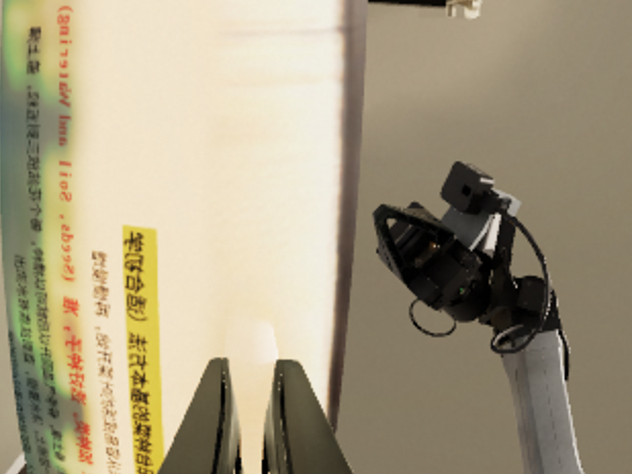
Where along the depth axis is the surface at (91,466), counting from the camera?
13.2 cm
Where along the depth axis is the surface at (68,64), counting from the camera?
10.8 cm
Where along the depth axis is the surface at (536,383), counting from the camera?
62.5 cm
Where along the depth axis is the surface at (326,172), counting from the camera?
10.4 cm
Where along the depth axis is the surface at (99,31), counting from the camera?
10.5 cm
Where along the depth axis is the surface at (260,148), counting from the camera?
10.4 cm
